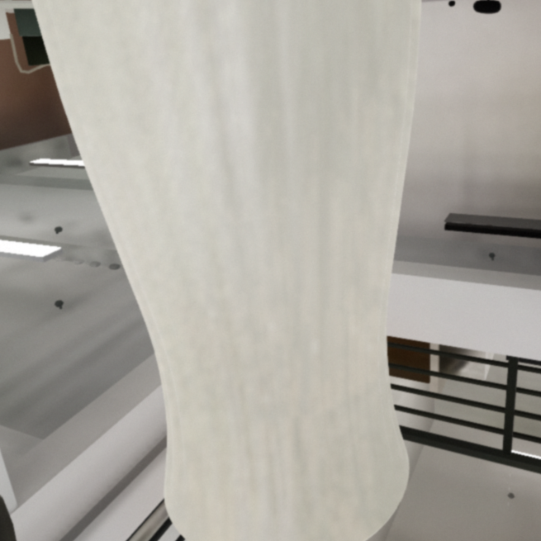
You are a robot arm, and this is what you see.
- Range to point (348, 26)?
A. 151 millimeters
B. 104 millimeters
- B.
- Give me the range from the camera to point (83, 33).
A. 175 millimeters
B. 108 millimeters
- B.
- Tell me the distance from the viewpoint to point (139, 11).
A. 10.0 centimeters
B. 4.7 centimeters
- A.
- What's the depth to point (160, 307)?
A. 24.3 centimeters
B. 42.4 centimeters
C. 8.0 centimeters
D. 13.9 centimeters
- D.
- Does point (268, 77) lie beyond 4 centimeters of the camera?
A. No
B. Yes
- B.
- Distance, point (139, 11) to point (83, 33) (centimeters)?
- 1.5 centimeters.
